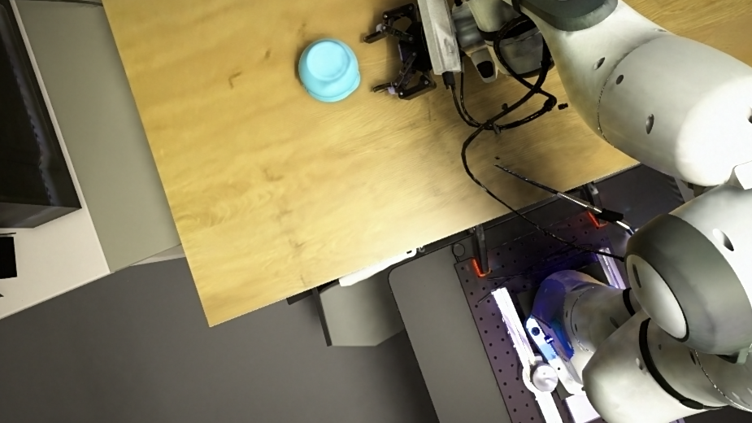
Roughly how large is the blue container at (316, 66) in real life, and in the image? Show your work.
Physical size ≈ 11.2 cm
Opposite edges: (319, 40), (338, 100)
Size in the image = √((338 − 319)² + (100 − 40)²) = 63 px
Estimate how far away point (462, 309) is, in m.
1.050
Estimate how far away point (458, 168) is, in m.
0.918
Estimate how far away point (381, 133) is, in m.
0.927
